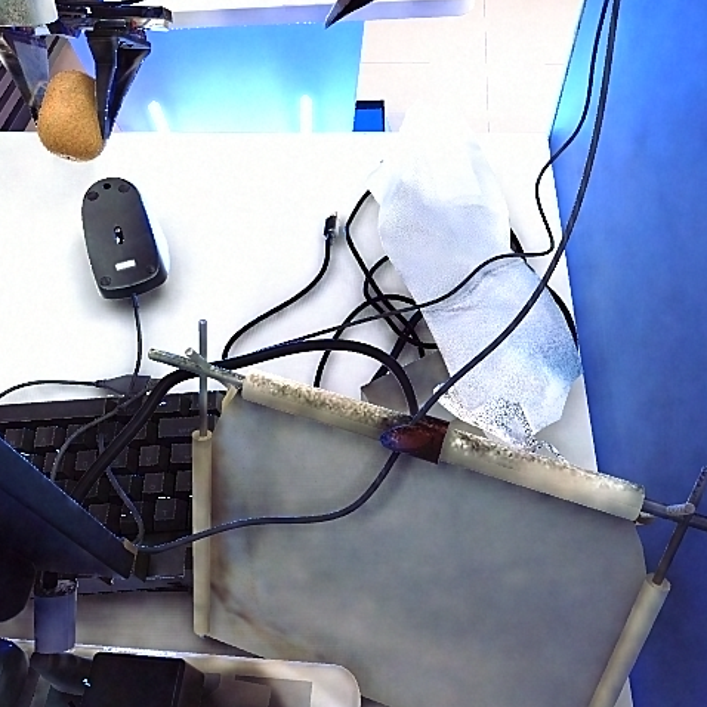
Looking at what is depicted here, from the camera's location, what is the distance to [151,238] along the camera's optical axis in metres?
0.496

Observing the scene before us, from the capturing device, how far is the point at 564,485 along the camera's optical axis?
0.794ft

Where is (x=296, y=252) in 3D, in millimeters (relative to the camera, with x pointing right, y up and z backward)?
(-47, 83, -527)

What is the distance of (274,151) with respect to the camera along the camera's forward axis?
1.977 ft

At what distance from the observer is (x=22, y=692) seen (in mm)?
315

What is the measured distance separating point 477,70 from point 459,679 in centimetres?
194.4

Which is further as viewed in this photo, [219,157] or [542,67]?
[542,67]

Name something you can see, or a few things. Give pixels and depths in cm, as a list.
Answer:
- crumpled white sheet (468,207): 50.1 cm
- brown kiwi (77,111): 50.9 cm
- black cable (571,219): 27.3 cm
- grey rectangular panel (457,576): 28.2 cm

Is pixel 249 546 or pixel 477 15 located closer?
pixel 249 546

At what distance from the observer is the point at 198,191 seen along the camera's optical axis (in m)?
0.576

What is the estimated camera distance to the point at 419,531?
0.280 m

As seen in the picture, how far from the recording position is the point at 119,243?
1.639 ft

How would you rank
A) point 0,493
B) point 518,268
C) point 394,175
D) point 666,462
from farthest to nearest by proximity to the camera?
point 394,175 → point 518,268 → point 666,462 → point 0,493

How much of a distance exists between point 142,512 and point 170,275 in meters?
0.222

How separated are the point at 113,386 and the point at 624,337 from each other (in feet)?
1.106

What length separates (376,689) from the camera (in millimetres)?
329

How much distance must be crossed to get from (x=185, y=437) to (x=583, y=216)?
0.322m

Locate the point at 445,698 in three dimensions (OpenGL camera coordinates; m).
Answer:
(0.046, -0.173, -0.316)
